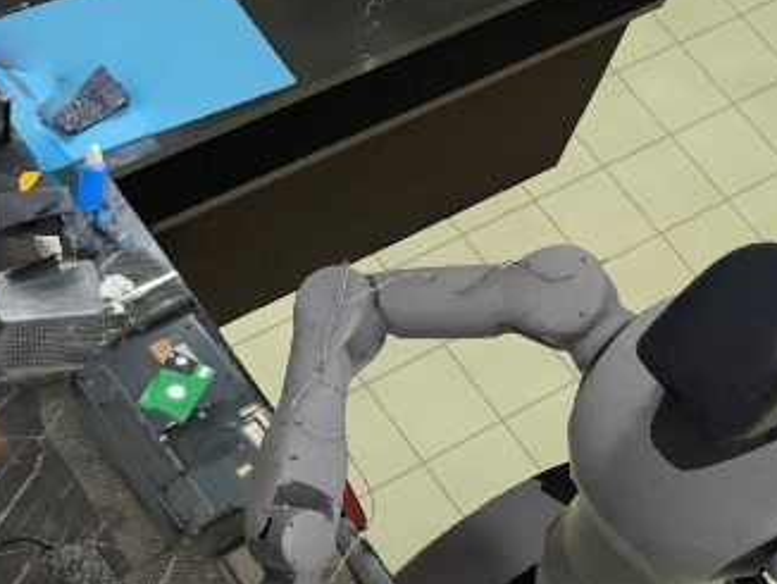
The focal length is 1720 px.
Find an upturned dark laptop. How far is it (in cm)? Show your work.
Position in the image: (179, 475)
Opposite edges: (124, 469), (246, 381)
Size in pixels = √((246 - 124)² + (469 - 381)²) = 150 px
Actual size ≈ 22.0 cm
Distance = focal length · actual size / size in pixels = 1720 · 22.0 / 150 = 252.3 cm
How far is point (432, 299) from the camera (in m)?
2.130
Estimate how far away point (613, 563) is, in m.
2.193
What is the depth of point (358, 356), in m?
2.202
